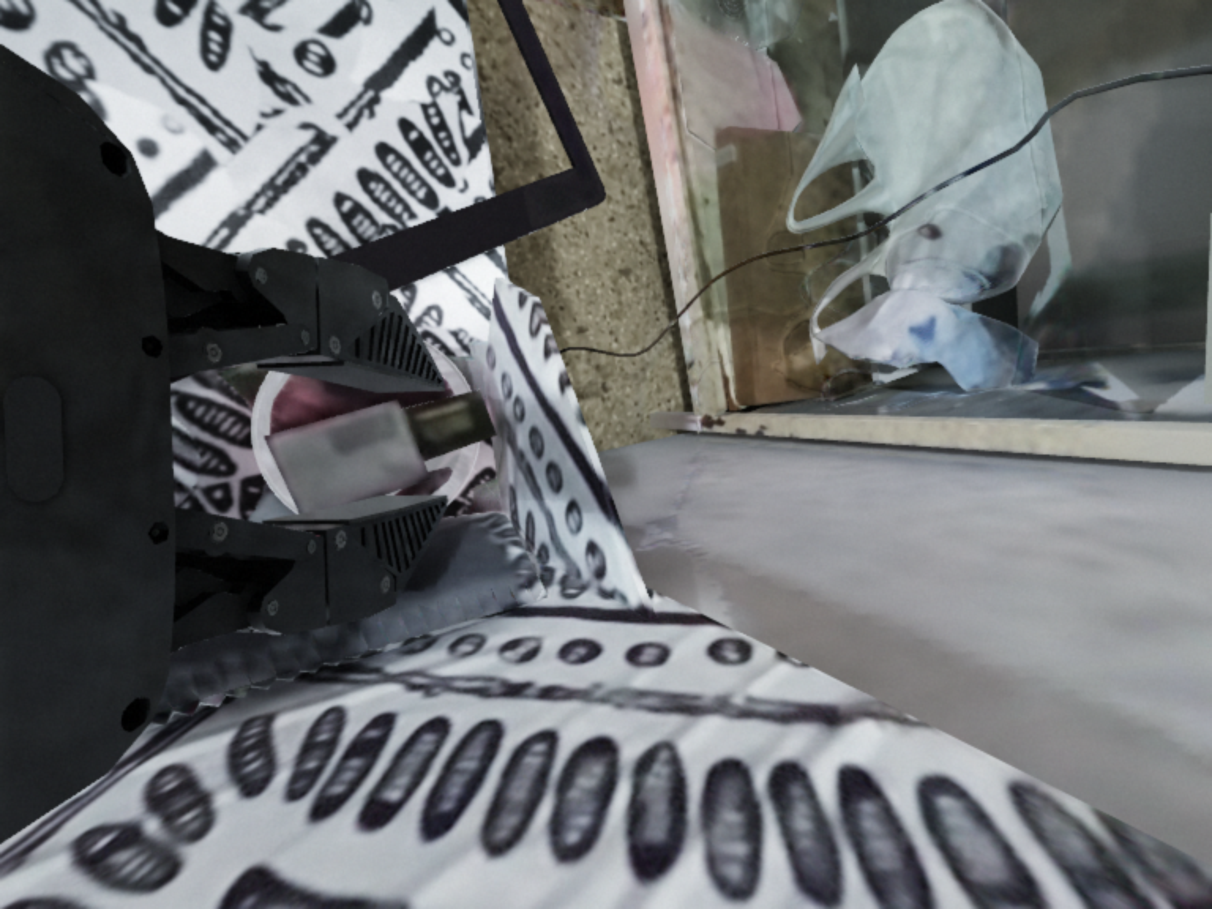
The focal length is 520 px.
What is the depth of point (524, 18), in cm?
25.2
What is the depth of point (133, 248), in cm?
6.6
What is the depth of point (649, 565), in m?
0.438
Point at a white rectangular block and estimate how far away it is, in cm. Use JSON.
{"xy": [381, 445], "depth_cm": 21.9}
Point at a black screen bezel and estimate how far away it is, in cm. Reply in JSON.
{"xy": [404, 254], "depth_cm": 23.3}
